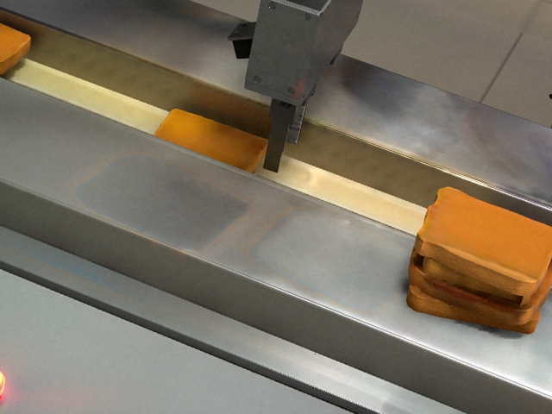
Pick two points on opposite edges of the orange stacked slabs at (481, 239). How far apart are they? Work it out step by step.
Actual size: about 8.9 cm
Edge pixels: (424, 217), (548, 266)
Size in the image = sqrt((548 - 424)^2 + (266 - 217)^2) = 133 px
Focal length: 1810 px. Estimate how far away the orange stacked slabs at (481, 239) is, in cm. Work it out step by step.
Depth = focal length * actual size / size in the image = 1810 * 8.9 / 133 = 121.1 cm
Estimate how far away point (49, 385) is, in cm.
115.4
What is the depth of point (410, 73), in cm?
310.7
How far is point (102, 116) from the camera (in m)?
1.35
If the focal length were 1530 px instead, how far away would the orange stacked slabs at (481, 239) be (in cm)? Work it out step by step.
Depth = focal length * actual size / size in the image = 1530 * 8.9 / 133 = 102.4 cm
